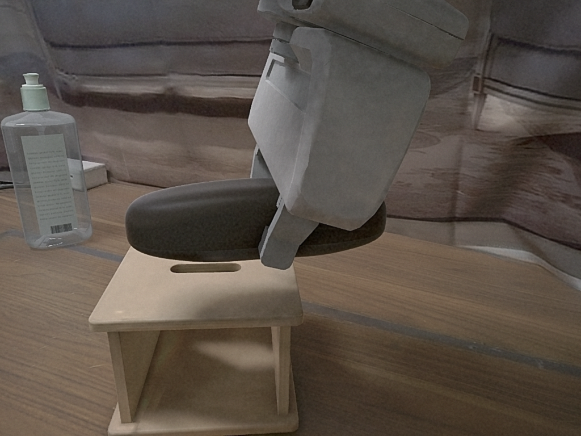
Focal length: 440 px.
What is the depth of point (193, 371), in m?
0.402
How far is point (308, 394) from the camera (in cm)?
39.2
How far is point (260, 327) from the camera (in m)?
0.466
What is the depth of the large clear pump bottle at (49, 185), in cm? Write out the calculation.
Real size ≈ 19.6 cm
Edge pixels: (35, 110), (62, 246)
Size in pixels = sqrt((62 - 35)^2 + (246 - 110)^2) = 139 px
Distance = focal length * real size / size in pixels = 440 * 19.6 / 139 = 62.0 cm
